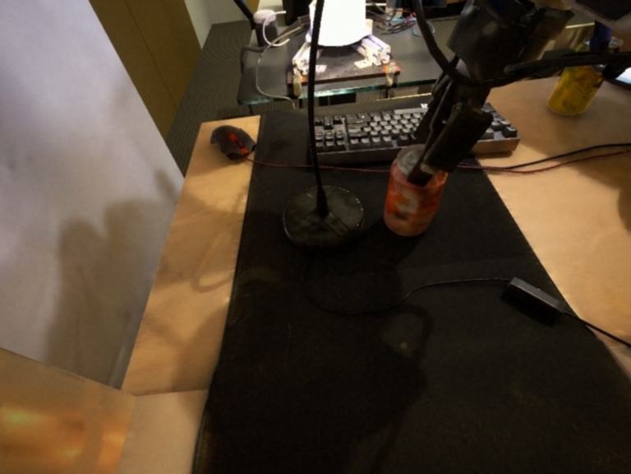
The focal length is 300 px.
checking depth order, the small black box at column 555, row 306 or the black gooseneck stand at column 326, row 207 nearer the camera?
the small black box
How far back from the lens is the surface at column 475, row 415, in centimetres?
26.6 centimetres
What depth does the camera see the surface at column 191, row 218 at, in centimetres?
49.2 centimetres
